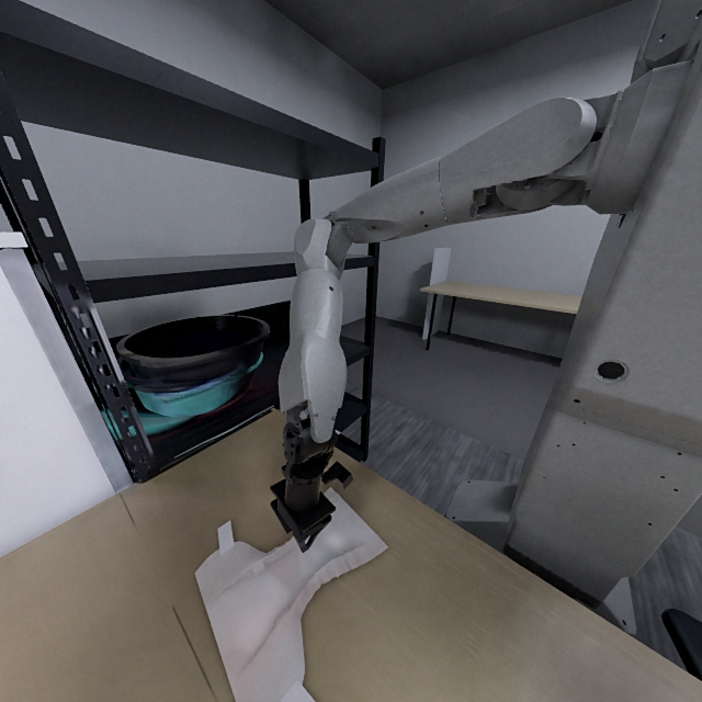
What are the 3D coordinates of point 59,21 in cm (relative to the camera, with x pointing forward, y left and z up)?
(36.4, 40.7, 46.1)

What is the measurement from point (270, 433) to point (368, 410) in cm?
74.1

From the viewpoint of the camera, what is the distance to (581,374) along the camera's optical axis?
348mm

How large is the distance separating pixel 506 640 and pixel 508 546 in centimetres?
23.2

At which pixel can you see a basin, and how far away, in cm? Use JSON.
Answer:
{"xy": [162, 355], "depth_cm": 91.0}

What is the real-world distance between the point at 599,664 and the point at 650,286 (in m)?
0.503

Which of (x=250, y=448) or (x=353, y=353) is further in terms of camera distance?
(x=353, y=353)

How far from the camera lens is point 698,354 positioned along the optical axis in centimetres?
28.1

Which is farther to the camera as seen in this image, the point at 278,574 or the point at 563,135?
the point at 278,574

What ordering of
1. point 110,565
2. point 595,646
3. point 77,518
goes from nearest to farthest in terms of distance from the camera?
1. point 595,646
2. point 110,565
3. point 77,518

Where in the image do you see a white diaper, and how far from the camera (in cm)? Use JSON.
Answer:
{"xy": [260, 616], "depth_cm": 38.8}

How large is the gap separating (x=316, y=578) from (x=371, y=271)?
1.004 m

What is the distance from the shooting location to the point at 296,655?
0.355 metres

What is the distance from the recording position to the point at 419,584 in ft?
1.422

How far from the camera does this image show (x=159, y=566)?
0.450 m

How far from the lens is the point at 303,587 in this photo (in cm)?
42.3

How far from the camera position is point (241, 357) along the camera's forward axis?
72.0cm

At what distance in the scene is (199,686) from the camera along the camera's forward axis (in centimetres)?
33.2

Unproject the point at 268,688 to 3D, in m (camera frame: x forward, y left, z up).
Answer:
(0.329, 0.105, -0.427)
